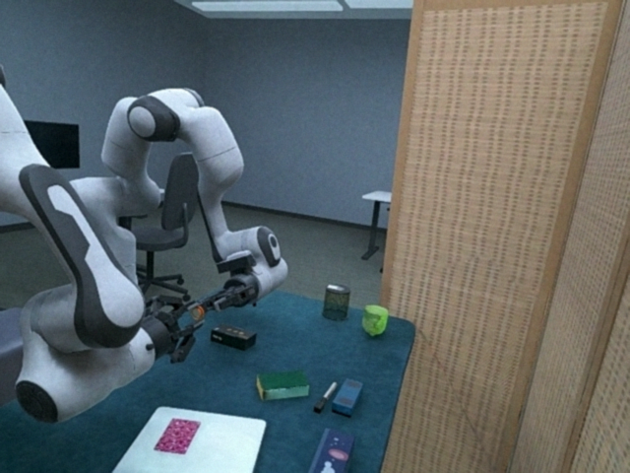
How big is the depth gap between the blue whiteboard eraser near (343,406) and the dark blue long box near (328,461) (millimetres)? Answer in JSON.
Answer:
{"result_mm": 180}
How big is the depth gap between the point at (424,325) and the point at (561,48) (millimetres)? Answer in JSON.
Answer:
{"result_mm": 299}
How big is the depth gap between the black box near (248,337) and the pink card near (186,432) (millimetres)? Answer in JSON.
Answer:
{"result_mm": 331}
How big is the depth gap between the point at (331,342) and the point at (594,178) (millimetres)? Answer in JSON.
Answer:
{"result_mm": 222}
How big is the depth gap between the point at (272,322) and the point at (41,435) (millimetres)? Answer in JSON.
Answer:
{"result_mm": 547}
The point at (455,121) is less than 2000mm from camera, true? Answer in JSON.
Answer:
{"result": true}
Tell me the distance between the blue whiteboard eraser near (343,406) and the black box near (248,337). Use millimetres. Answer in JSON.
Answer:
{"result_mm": 340}
